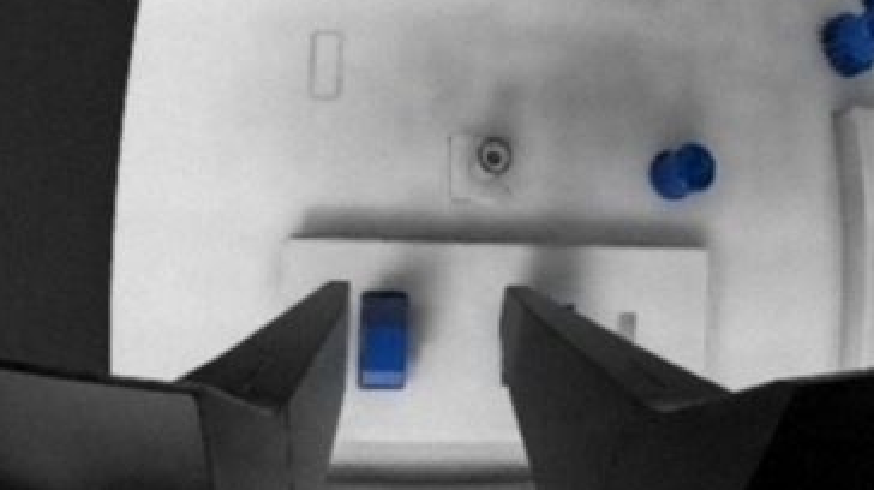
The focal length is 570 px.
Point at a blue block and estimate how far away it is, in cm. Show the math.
Location: (387, 349)
Edge pixels: (385, 298), (385, 384)
Size in the image = 384 - 298 = 86 px
Real size ~ 2.0 cm
Depth = focal length * real size / size in the image = 570 * 2.0 / 86 = 13.3 cm
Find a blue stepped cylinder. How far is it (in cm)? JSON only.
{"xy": [692, 157], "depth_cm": 13.4}
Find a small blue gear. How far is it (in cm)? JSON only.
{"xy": [855, 37], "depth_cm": 13.3}
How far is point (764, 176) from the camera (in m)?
0.15
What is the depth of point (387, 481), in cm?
14.3
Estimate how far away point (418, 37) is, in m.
0.15
